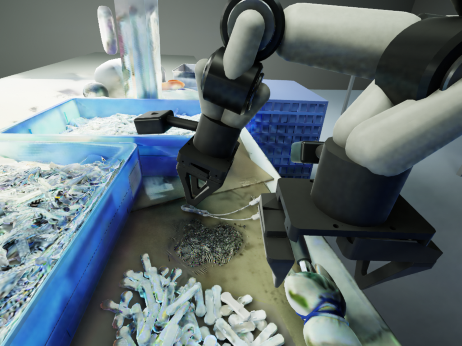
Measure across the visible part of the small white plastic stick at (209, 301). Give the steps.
True size ≈ 4.0 cm
Edge pixels: (209, 288), (209, 325)
Size in the image = 325 − 288 = 37 px
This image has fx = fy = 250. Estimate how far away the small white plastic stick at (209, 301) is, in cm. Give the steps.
Distance from the camera = focal length × true size / size in the image = 250 × 4.0 / 37 = 27.0 cm
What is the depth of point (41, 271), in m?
0.22
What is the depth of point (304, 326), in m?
0.23
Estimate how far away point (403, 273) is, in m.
0.20
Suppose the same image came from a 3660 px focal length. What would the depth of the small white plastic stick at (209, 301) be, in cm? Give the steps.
Distance from the camera = focal length × true size / size in the image = 3660 × 4.0 / 37 = 395.7 cm
